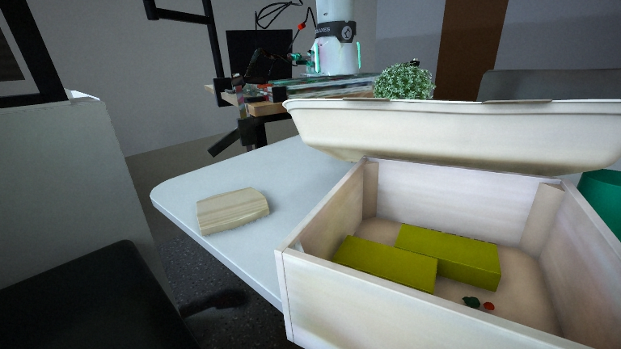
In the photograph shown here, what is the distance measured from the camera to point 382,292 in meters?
0.094

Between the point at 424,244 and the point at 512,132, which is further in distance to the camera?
the point at 424,244

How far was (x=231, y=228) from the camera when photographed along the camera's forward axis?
0.238 metres

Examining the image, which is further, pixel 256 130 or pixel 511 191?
pixel 256 130

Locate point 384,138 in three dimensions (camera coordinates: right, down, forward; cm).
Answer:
(5.2, -2.5, 17.9)

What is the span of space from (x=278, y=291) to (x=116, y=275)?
1.822ft

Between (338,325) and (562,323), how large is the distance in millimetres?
119

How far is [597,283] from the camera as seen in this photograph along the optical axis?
110 millimetres

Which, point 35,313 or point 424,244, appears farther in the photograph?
point 35,313

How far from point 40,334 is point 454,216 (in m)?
0.645

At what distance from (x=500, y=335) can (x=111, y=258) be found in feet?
2.449

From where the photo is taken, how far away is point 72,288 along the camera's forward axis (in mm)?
514

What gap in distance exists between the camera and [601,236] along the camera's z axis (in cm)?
11.2

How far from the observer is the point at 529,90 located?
3.082 ft

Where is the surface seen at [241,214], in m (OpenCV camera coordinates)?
(-0.066, 0.038, 0.246)

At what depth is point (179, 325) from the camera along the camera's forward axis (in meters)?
0.433

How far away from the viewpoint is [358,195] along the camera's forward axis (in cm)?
20.8

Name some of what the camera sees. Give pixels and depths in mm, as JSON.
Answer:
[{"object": "yellow block", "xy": [484, 262], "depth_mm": 155}, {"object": "green plant", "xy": [399, 86], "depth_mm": 504}]
